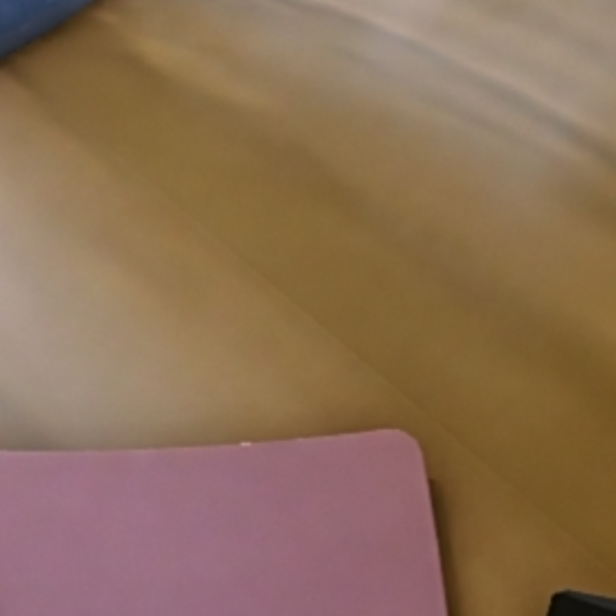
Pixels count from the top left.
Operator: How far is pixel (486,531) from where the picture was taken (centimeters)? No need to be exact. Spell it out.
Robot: Eleven centimetres
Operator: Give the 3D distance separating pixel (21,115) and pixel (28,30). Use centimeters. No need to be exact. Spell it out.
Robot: Five centimetres
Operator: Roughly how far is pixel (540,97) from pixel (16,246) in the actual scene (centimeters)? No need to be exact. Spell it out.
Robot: Eighteen centimetres
